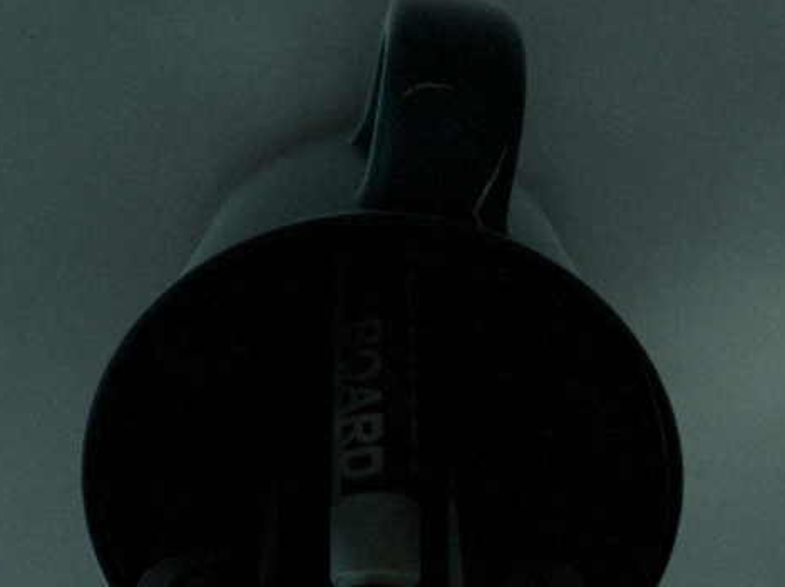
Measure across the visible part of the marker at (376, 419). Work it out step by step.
Actual size ≈ 1.7 cm
Opposite edges: (331, 419), (418, 419)
Size in the image = 418 - 331 = 87 px
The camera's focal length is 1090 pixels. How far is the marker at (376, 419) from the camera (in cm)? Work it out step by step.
Depth = focal length × actual size / size in the image = 1090 × 1.7 / 87 = 21.3 cm
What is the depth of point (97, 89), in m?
0.264
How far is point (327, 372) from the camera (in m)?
0.272
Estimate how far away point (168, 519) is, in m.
0.210
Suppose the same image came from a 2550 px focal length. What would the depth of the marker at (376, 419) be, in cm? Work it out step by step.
Depth = focal length × actual size / size in the image = 2550 × 1.7 / 87 = 49.8 cm
